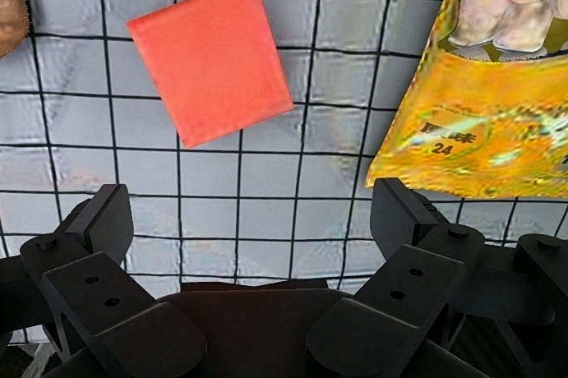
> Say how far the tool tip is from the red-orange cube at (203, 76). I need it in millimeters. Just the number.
105
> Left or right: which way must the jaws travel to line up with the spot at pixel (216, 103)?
left
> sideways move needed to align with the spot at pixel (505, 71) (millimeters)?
160 right
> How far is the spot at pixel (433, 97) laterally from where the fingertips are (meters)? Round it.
0.12 right
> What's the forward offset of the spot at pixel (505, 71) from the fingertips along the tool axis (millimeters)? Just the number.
130
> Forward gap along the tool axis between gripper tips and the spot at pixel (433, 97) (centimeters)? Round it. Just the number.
14
